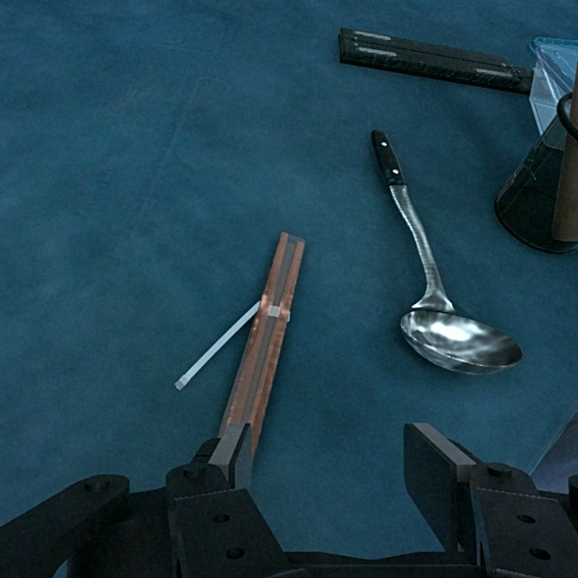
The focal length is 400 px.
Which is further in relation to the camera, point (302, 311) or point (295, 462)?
point (302, 311)

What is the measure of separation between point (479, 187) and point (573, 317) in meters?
0.146

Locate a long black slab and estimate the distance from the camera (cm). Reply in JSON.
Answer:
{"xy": [385, 54], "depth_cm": 47.9}

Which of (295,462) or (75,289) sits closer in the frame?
(295,462)

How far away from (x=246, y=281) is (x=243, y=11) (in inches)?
16.55

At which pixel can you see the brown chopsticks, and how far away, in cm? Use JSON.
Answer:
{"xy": [257, 380], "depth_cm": 23.8}

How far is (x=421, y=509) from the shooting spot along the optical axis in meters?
0.116

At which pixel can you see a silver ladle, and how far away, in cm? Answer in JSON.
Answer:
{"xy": [470, 341], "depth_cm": 28.0}

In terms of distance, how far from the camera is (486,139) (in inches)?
17.28

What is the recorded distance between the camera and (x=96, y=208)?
303mm

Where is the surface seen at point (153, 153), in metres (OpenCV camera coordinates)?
(-0.115, -0.115, 0.346)

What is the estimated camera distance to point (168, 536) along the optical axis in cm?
8.1

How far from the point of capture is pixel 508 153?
1.414 feet

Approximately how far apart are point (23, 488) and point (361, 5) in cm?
68.0

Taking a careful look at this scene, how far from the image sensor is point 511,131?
45.6cm

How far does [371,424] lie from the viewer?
9.61 inches

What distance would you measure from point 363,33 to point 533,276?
1.192 feet

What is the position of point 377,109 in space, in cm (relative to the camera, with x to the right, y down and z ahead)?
(9.5, -19.4, 43.8)

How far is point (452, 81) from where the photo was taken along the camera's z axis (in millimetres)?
497

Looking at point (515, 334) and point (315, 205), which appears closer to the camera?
point (515, 334)
